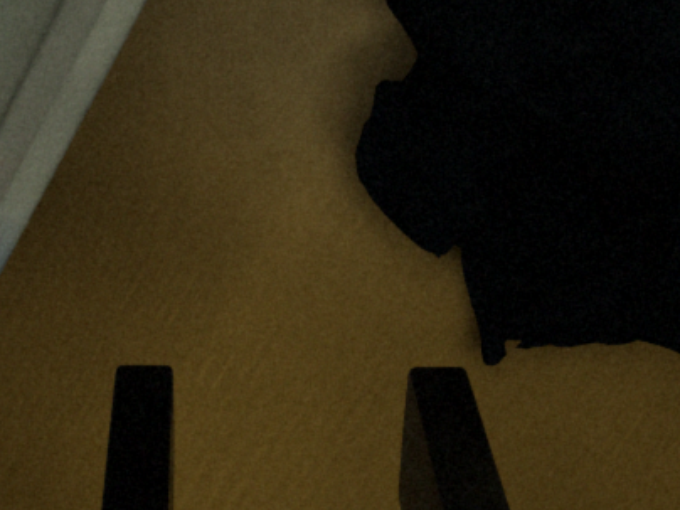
the surface at (59, 327) distance (gripper tips)	26.7 centimeters.
gripper tip distance to the surface at (142, 148)	24.4 centimeters.
